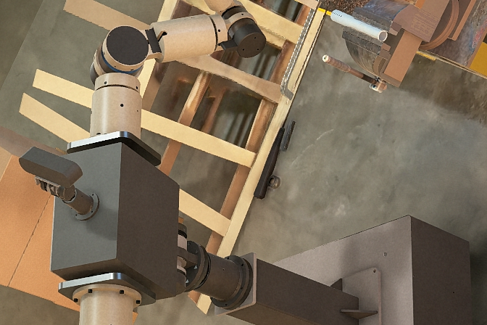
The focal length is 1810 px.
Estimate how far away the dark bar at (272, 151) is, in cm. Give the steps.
Physical size ≈ 23.4 cm
Opposite edges: (258, 198), (281, 127)
Size in pixels = √((281 − 258)² + (198 − 127)²) = 75 px
Depth = focal length × physical size / size in pixels = 1810 × 23.4 / 75 = 564.7 cm
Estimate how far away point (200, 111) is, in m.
5.959
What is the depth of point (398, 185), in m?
5.195
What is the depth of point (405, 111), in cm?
526.9
